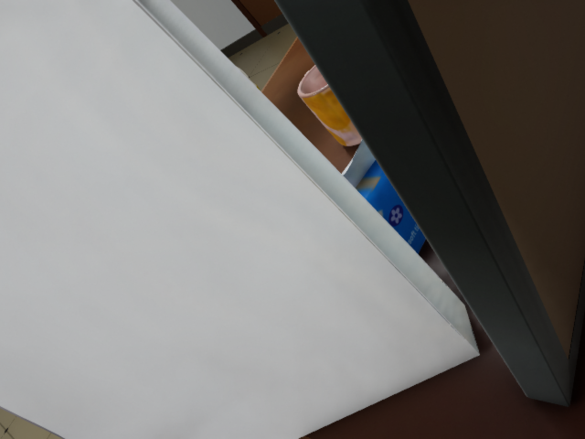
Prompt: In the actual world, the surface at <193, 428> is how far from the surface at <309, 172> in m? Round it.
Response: 0.25

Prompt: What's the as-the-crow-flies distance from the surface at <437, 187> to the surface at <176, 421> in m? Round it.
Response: 0.33

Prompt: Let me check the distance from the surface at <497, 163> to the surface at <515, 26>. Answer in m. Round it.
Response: 0.06

